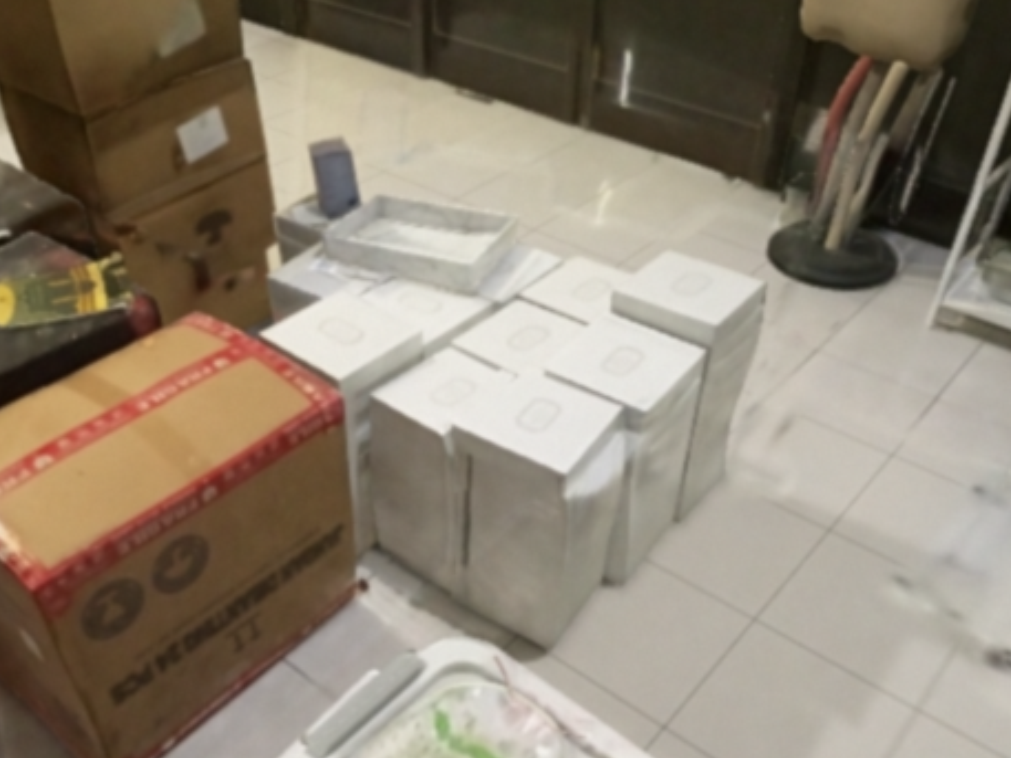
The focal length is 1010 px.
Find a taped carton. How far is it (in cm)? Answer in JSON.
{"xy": [140, 564], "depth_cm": 137.8}
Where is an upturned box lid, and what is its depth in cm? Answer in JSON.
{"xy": [470, 272], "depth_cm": 186.2}
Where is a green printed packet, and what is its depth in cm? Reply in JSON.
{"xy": [472, 734], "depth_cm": 56.7}
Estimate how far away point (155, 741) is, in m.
1.564
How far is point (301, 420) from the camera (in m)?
1.522
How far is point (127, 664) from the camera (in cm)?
143.6
